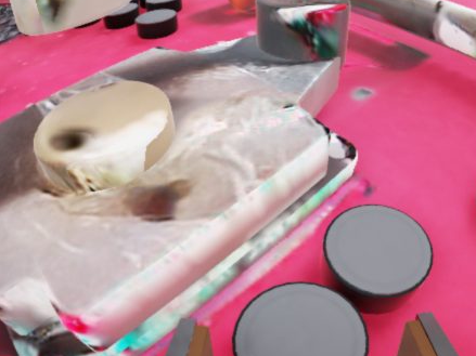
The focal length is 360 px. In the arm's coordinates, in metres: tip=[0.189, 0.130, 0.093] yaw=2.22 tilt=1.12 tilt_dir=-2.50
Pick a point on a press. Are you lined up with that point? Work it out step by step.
Press: at (185, 171)
Spot straight below the gripper: (306, 355)
Gap right in the picture ~ -0.034 m
Gap up in the picture ~ 0.048 m
Picture right, in the arm's axes = (cos(yaw), sin(yaw)) = (cos(2.22), sin(2.22)) = (-0.605, 0.797)
Picture up, in the arm's axes = (-sin(yaw), cos(yaw)) = (-0.797, -0.605)
Move = gap right * picture right + gap up * picture up = -0.034 * (-0.605, 0.797) + 0.048 * (-0.797, -0.605) = (-0.018, -0.056) m
Target = tip + move = (0.189, 0.130) + (-0.018, -0.056) = (0.171, 0.074) m
Distance to move = sqrt((-0.018)**2 + (-0.056)**2) = 0.059 m
Lined up (within 0.02 m)? 0.059 >= 0.02, so no
